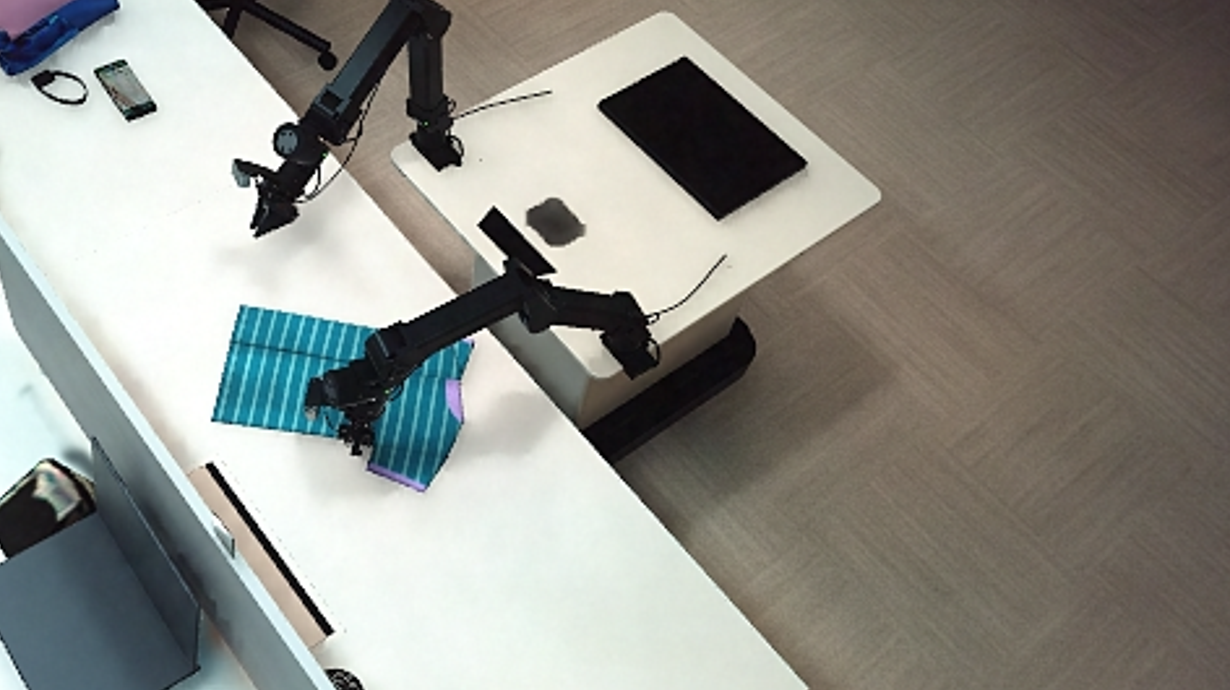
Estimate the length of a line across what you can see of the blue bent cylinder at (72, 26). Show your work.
Real size ≈ 28.1 cm
Edges: (0, 52), (119, 10)
Size in the image = √((119 − 0)² + (52 − 10)²) = 126 px
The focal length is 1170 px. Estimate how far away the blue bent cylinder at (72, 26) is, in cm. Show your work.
Distance = focal length × real size / size in the image = 1170 × 28.1 / 126 = 260.9 cm
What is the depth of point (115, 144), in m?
2.359
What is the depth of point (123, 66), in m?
2.462
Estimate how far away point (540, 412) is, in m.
2.115
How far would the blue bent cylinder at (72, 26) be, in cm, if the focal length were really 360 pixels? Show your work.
Distance = focal length × real size / size in the image = 360 × 28.1 / 126 = 80.3 cm
